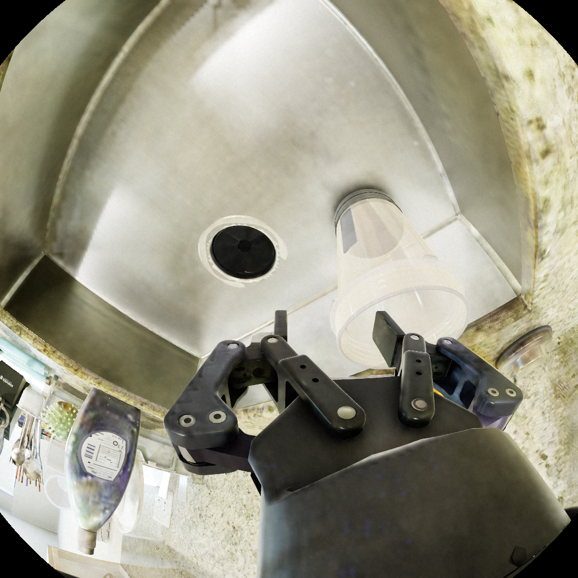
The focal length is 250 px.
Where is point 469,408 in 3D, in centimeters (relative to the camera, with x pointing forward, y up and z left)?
(8.3, -5.3, -8.0)

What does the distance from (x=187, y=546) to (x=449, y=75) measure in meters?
0.83

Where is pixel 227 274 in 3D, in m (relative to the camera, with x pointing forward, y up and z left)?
(0.344, 0.020, 0.086)

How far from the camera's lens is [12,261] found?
19.1cm

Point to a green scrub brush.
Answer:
[61, 419]

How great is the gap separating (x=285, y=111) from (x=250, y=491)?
0.57 m

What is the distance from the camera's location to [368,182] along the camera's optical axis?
0.782ft

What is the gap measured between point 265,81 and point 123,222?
0.24 metres

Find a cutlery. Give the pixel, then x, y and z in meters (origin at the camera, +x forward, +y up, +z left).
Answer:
[36,421], at (0.269, -0.267, 0.506)

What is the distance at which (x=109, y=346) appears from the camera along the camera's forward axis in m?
0.34

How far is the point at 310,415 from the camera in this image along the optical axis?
2.93 inches

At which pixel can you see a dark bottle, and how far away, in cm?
(97, 419), 26.7 cm

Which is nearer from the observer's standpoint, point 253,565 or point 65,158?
point 65,158

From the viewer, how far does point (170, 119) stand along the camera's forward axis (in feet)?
0.62

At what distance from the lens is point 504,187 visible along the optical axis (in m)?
0.11

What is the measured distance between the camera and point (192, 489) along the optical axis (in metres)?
0.45

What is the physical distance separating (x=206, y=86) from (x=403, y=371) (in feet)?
0.86

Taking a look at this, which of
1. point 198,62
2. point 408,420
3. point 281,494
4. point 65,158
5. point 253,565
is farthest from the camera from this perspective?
point 253,565

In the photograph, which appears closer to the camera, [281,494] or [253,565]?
[281,494]

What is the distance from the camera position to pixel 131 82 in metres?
0.15
